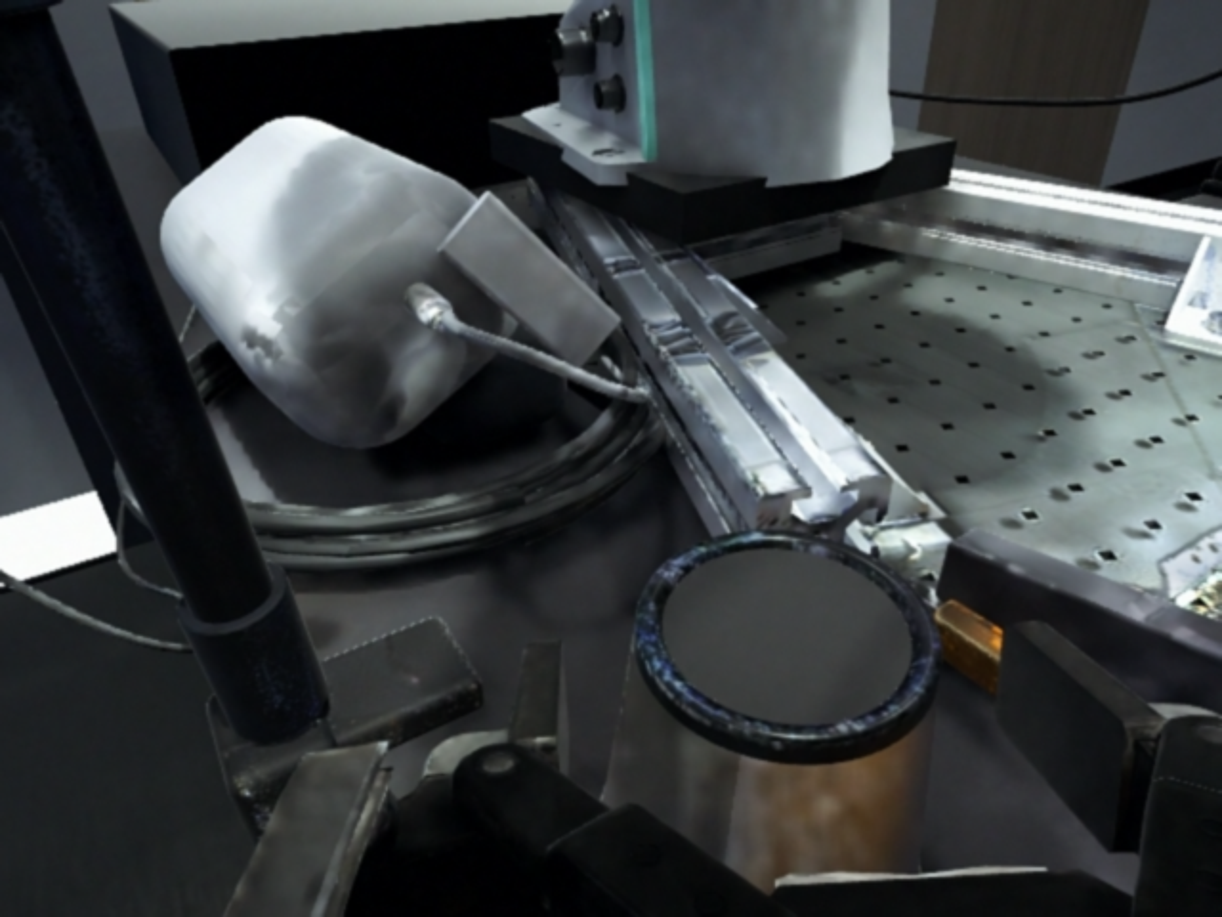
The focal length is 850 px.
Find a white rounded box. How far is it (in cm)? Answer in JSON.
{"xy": [302, 226], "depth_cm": 26.6}
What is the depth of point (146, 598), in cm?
143.3
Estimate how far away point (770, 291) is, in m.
0.437
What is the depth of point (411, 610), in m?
0.257
